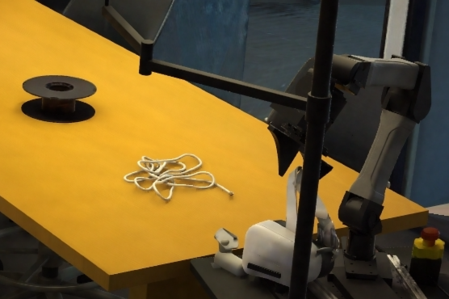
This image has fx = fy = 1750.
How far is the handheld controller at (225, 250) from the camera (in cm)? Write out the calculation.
Real size ~ 10.3 cm
Edges: (220, 228), (231, 273)
Size in the image = sqrt((231 - 220)**2 + (273 - 228)**2) = 46 px
Depth = focal length * real size / size in the image = 1750 * 10.3 / 46 = 391.8 cm
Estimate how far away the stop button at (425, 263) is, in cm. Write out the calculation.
Real size ~ 12.9 cm
Edges: (421, 285), (432, 228)
Size in the image = sqrt((432 - 421)**2 + (285 - 228)**2) = 58 px
Depth = focal length * real size / size in the image = 1750 * 12.9 / 58 = 389.2 cm
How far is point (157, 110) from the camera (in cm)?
480.4
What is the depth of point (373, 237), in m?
3.810
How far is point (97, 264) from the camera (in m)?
3.814
